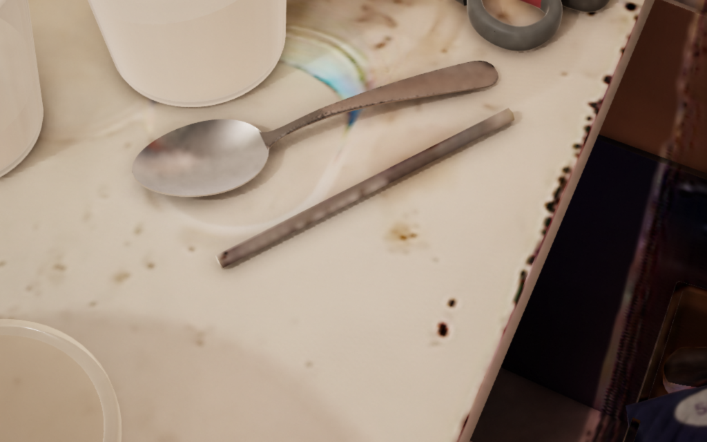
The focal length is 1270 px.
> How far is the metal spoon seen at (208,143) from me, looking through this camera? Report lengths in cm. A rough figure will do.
approx. 57cm
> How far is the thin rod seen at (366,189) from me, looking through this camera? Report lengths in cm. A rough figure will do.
approx. 55cm
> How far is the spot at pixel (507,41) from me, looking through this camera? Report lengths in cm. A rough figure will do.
approx. 59cm
